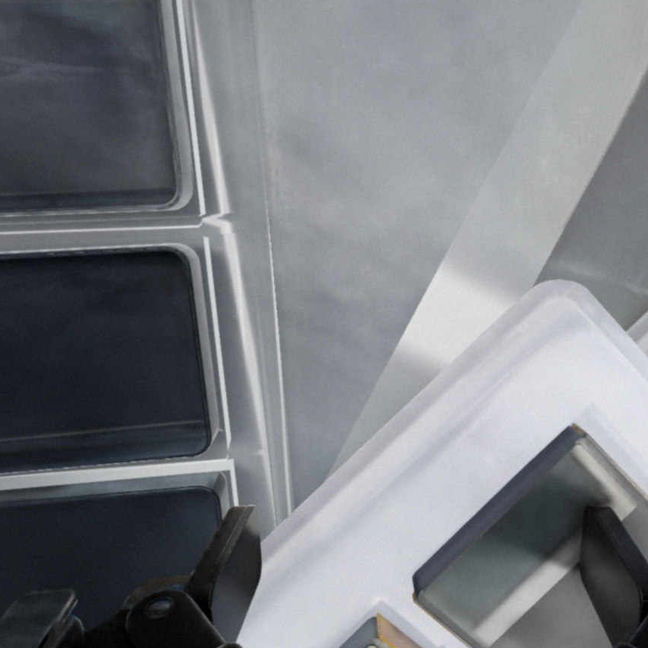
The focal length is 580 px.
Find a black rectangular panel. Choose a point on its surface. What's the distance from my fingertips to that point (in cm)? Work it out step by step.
Where the fingertips would meet: at (419, 511), depth ≈ 16.8 cm
Black rectangular panel: at (97, 370), depth ≈ 19.6 cm
Forward = object depth - fingertip depth = 19.6 - 16.8 = 2.8 cm
Right of the fingertips ≈ -10.8 cm
Down from the fingertips ≈ -3.9 cm
Distance = √(forward² + right² + down²) = √(2.8² + (-10.8)² + (-3.9)²) = 11.8 cm
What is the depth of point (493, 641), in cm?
15.8
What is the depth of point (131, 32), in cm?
17.6
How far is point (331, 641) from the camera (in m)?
0.155
